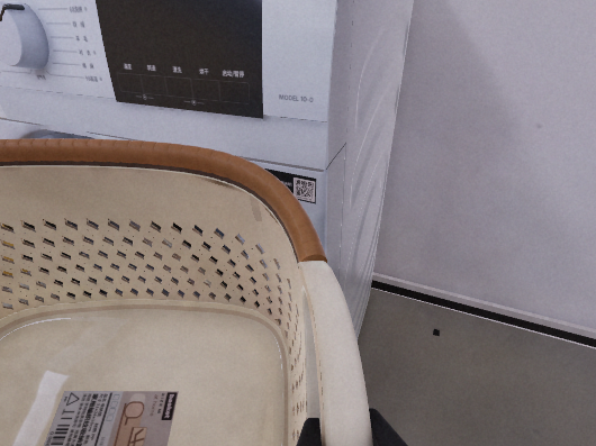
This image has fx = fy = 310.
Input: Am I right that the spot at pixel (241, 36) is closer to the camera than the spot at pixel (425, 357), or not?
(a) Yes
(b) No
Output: (a)
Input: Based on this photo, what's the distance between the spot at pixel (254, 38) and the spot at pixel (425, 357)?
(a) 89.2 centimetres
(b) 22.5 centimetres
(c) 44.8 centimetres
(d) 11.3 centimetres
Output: (a)
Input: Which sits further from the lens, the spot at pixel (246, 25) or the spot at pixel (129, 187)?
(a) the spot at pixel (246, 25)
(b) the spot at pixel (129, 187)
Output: (a)
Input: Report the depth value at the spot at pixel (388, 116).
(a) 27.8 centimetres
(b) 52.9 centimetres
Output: (b)
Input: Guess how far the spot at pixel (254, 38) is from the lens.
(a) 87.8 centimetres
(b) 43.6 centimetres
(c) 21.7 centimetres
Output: (c)
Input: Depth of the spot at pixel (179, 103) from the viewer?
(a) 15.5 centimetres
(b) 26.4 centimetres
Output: (b)
